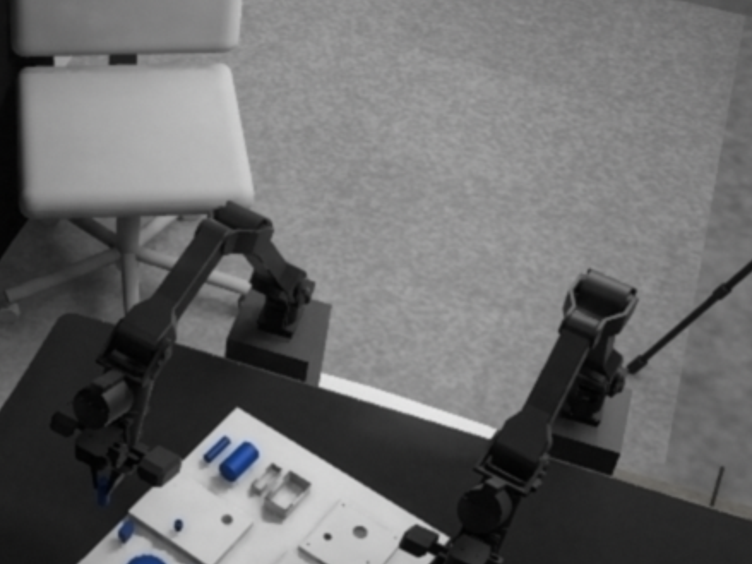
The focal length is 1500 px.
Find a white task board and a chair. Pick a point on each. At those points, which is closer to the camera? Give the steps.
White task board: at (292, 518), depth ≈ 219.0 cm
Chair: at (170, 131), depth ≈ 338.5 cm
Compare the depths: 219.0 < 338.5
Closer to the camera: white task board
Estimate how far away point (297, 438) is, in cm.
230.7
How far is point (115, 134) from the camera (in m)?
3.370
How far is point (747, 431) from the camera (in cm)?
349.4
